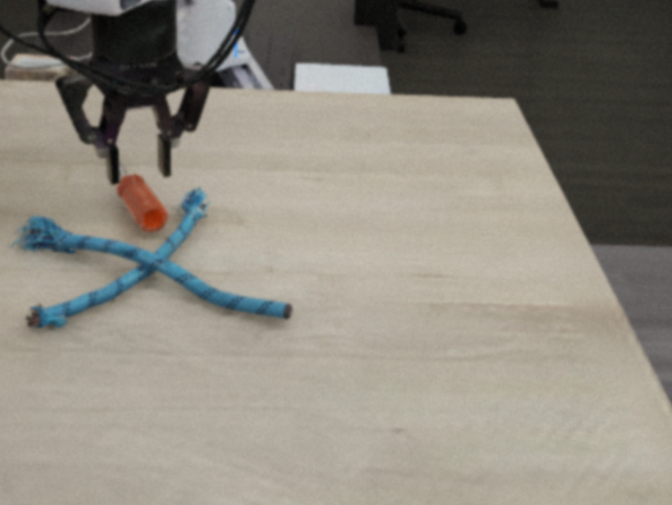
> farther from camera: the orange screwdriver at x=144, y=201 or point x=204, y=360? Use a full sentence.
Of the orange screwdriver at x=144, y=201 and point x=204, y=360, the one with the larger depth is the orange screwdriver at x=144, y=201.
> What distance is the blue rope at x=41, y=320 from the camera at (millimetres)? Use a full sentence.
The distance between the camera and the blue rope at x=41, y=320 comes out to 864mm.
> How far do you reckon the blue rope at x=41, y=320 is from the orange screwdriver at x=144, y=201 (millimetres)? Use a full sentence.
A string stretched from the blue rope at x=41, y=320 to the orange screwdriver at x=144, y=201 would measure 174mm.
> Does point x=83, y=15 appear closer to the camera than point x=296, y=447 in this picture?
No.
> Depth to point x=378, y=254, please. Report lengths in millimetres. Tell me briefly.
From the viewpoint of this photo, point x=378, y=254 is 1009mm away.
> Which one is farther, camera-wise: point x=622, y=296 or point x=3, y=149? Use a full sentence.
In this photo, of point x=622, y=296 and point x=3, y=149, the more distant one is point x=622, y=296.
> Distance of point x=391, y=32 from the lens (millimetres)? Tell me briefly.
Point x=391, y=32 has a depth from the camera of 2070mm.
